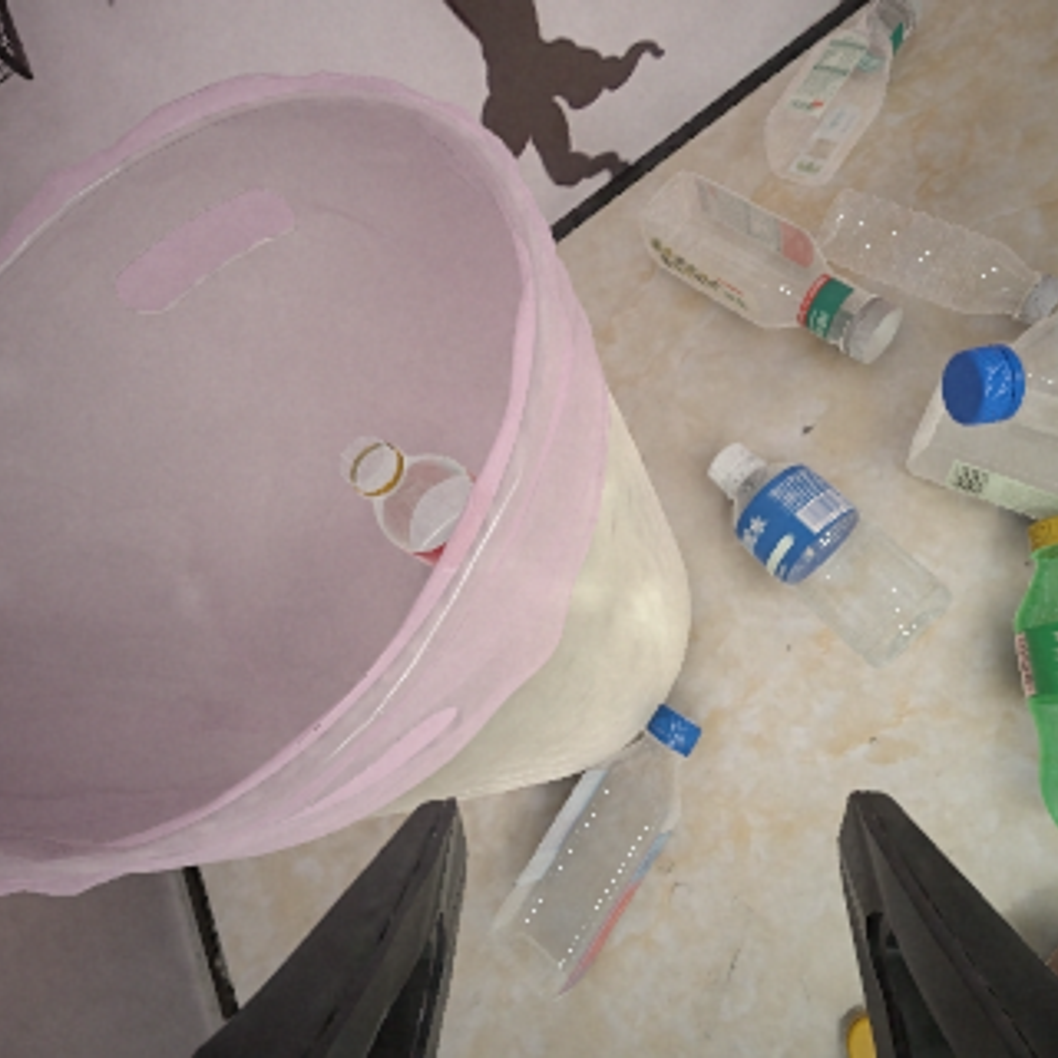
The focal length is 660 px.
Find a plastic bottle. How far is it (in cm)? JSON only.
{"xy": [576, 851], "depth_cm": 35.4}
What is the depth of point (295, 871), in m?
0.45
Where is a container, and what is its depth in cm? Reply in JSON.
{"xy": [200, 659], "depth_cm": 31.0}
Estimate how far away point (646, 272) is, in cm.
54.4
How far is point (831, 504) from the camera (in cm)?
37.5
